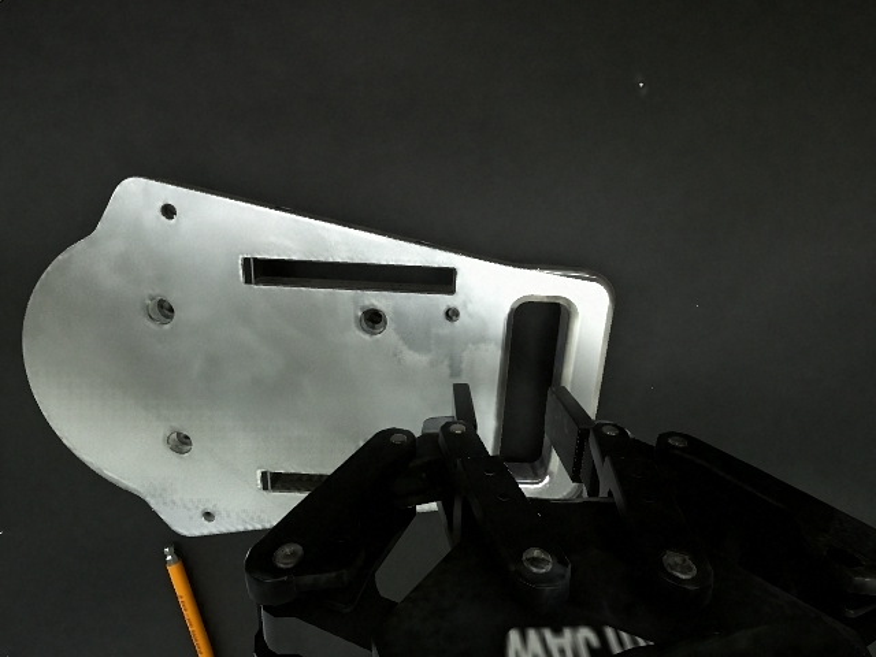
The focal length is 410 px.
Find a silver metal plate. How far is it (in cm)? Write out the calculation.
Position in the image: (169, 416)
Edges: (23, 325), (502, 426)
Size in pixels = √((502 − 23)² + (426 − 325)²) = 490 px
Physical size ≈ 23.6 cm
Depth = focal length × physical size / size in pixels = 410 × 23.6 / 490 = 19.7 cm
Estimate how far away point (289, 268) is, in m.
0.207
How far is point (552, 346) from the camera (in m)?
0.217
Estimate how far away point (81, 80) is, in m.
0.185
